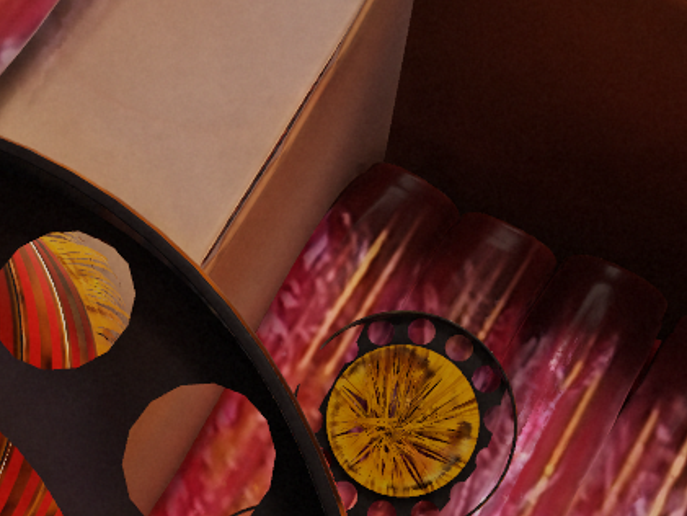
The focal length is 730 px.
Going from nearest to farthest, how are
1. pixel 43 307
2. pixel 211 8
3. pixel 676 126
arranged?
pixel 43 307 < pixel 211 8 < pixel 676 126

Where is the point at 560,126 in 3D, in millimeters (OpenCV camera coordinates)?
(154, -93, 529)

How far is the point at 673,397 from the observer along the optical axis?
51.6 cm

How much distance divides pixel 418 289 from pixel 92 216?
466 mm

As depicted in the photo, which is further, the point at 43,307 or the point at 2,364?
the point at 43,307

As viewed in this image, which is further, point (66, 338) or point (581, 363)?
point (581, 363)

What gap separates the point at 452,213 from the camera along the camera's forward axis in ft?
1.957

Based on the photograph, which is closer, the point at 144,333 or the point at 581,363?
the point at 144,333

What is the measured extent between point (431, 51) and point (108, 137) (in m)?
0.259

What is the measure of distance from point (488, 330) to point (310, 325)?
132 mm

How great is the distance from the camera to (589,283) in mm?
535

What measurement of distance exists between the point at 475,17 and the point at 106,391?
43.1cm

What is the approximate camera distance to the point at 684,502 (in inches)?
19.05

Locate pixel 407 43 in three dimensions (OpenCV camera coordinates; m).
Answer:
(0.046, -0.153, 0.538)

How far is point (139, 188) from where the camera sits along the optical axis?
0.355 m

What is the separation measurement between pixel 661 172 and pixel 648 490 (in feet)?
0.716

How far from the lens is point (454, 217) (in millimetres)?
600

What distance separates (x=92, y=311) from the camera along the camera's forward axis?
26.3 cm

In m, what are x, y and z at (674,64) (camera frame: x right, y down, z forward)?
(0.189, -0.110, 0.427)

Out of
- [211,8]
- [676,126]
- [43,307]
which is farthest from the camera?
[676,126]

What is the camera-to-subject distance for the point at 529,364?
1.712 feet

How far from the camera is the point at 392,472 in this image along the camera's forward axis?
514mm

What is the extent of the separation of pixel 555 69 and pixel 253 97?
21.7 cm
